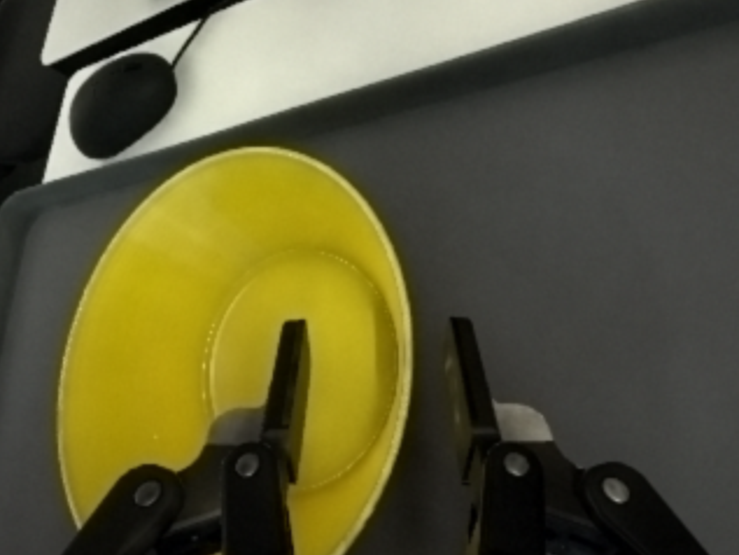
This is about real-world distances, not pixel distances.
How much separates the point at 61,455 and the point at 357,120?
214 mm

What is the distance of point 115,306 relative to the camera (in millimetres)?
238

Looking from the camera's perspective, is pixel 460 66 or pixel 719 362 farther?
pixel 460 66

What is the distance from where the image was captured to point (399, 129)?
0.247 m

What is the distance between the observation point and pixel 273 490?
9.6 centimetres

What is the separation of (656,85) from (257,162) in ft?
0.567

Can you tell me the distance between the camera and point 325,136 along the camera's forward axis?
26.8cm

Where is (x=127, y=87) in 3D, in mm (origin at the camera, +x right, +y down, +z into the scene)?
(-173, -138, 324)

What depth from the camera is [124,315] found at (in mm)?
241

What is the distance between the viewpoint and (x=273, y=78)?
301 millimetres

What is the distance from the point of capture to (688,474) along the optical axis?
167 mm

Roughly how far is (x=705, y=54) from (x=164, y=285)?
270 mm

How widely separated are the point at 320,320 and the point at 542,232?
11.3cm

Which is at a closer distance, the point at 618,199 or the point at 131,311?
the point at 618,199

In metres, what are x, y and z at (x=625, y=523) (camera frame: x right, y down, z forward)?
(0.047, 0.044, 0.092)

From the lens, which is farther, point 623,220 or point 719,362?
point 623,220

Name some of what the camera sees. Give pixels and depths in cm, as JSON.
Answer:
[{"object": "black computer mouse", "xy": [143, 92], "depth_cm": 32.5}]

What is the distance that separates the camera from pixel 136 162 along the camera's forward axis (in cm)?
30.9
